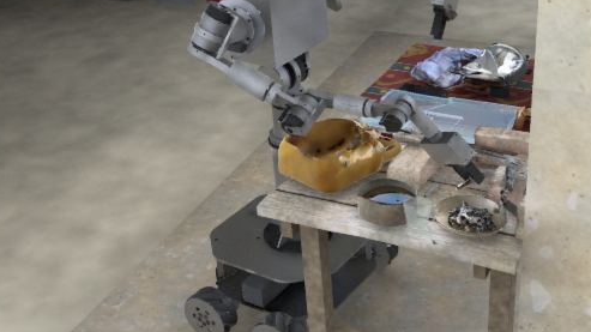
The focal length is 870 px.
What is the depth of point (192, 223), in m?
3.78
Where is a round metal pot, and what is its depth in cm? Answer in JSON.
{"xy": [380, 210], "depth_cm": 229.6}
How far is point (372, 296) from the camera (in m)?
3.33
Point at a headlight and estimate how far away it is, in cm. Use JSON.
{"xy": [493, 64], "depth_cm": 306.8}
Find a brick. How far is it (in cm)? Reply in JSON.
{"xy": [508, 144], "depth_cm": 256.5}
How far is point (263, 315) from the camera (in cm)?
323.7
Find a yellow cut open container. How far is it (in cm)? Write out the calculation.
Pixel: (301, 161)
Opposite edges: (286, 176), (376, 133)
Size in the image = √((376 − 286)² + (176 − 133)²) = 100 px
Physical size ≈ 29.9 cm
Distance from the camera = focal length × physical size / size in the image = 870 × 29.9 / 100 = 260.1 cm
